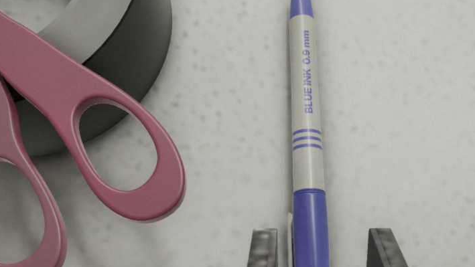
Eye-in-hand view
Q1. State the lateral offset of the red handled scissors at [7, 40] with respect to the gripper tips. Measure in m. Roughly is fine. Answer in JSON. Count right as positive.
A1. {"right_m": -0.10}

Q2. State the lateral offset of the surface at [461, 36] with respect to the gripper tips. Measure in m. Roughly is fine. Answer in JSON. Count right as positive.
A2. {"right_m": 0.06}

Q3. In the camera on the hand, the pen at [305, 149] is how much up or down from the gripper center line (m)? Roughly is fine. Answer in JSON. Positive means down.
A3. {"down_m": -0.02}

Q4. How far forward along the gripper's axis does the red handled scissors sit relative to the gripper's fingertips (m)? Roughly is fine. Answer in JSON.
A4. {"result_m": 0.03}

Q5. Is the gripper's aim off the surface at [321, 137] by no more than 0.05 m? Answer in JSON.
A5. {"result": true}

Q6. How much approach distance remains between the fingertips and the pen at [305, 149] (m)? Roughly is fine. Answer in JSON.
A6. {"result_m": 0.05}

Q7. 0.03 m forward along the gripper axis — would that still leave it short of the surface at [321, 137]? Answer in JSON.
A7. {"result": true}

